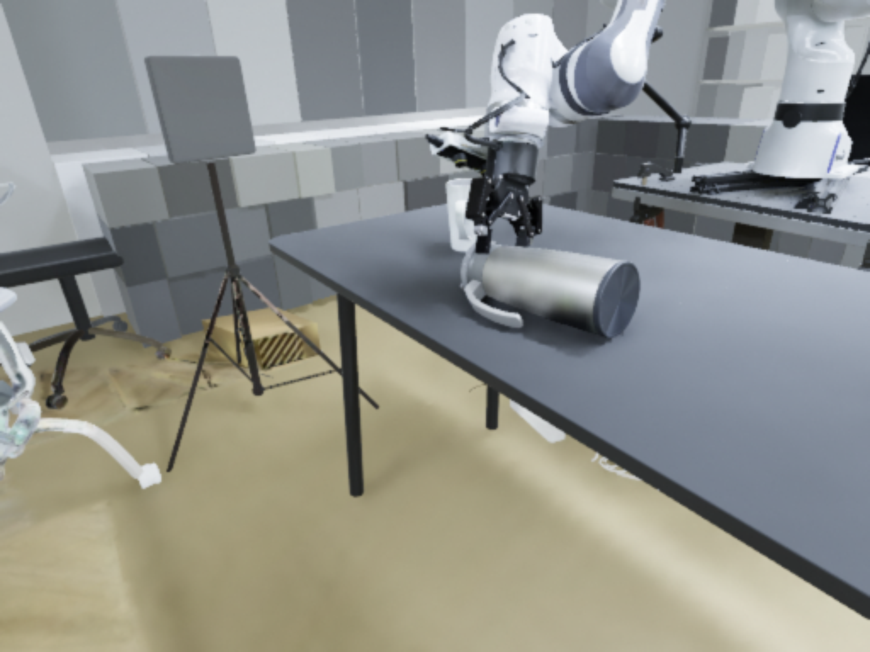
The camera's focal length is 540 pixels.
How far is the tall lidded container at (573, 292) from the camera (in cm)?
74.1
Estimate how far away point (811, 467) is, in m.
0.45
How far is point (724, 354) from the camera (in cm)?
63.4
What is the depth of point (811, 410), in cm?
52.6
